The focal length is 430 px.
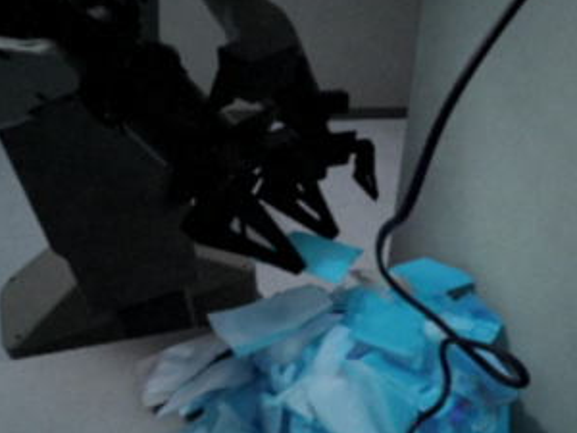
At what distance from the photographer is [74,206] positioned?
644 millimetres

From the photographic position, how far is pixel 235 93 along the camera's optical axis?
262mm

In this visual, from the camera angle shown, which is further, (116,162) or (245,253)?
(116,162)

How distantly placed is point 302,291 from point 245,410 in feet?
0.318

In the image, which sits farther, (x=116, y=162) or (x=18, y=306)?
(x=18, y=306)

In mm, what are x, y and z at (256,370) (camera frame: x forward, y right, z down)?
(350, -20, 124)

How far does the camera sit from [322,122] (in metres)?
0.610

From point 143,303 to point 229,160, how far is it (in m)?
0.554

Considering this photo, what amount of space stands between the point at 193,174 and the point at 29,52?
0.113 meters

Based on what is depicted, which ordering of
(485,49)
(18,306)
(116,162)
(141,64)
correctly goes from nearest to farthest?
1. (485,49)
2. (141,64)
3. (116,162)
4. (18,306)

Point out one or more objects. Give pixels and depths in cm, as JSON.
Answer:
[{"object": "pale blue offcut", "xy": [197, 353], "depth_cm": 40.7}]

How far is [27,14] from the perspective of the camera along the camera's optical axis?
317 millimetres

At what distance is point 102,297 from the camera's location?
728mm

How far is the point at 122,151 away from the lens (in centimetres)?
63.1

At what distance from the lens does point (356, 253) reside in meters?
0.323

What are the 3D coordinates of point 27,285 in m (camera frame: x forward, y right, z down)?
(1.014, -0.493, 0.149)

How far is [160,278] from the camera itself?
2.468 ft
